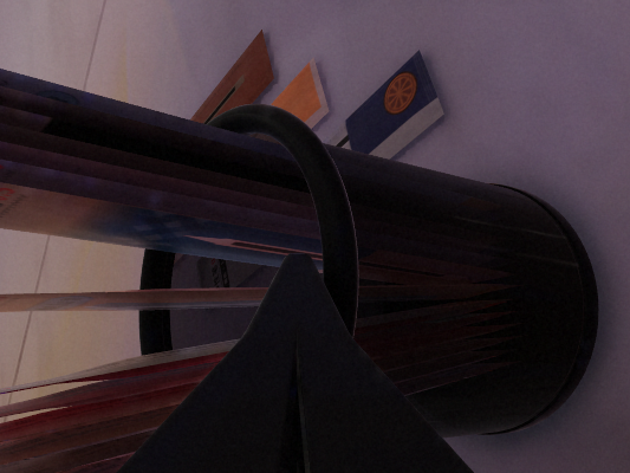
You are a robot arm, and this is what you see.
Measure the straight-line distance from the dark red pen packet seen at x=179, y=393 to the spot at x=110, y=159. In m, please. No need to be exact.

Approximately 0.05 meters

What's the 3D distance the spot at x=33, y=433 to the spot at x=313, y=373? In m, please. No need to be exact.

Approximately 0.06 meters

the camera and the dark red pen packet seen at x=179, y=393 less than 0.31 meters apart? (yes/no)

Yes

